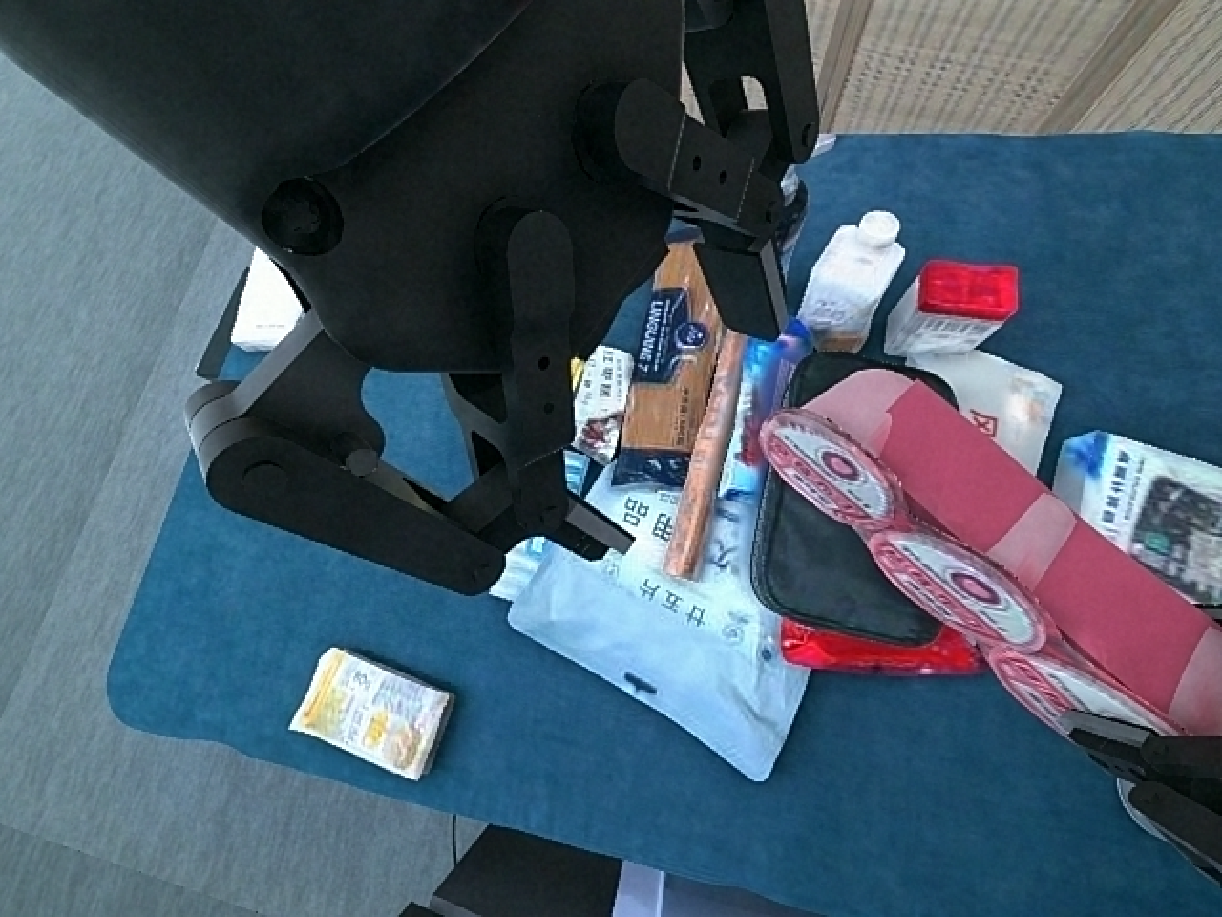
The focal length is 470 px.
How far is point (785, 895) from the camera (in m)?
0.34
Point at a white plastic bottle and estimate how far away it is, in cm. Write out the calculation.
Location: (852, 274)
Edge pixels: (811, 276), (876, 305)
Apparent size = sqrt((876 - 811)^2 + (305 - 276)^2) = 71 px
Actual size ≈ 5.5 cm
Depth = focal length * actual size / apparent size = 470 * 5.5 / 71 = 36.4 cm
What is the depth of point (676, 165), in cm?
8.4
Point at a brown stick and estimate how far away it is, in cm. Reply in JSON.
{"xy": [716, 440], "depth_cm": 39.4}
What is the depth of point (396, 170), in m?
0.06
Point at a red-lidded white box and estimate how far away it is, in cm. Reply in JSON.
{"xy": [953, 310], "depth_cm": 36.3}
